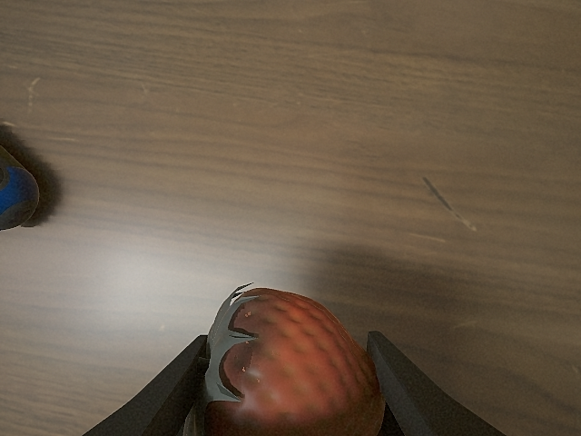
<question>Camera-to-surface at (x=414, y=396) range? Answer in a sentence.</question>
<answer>In camera coordinates, the surface at (x=414, y=396) has a depth of 7.1 centimeters.</answer>
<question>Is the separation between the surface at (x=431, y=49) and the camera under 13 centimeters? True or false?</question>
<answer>False.</answer>
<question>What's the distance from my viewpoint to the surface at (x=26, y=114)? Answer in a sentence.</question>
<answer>From the viewpoint of this photo, the surface at (x=26, y=114) is 20.3 centimeters away.</answer>
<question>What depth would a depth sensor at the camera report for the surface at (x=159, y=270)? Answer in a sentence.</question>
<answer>The surface at (x=159, y=270) sits 19.7 centimeters from the camera.</answer>
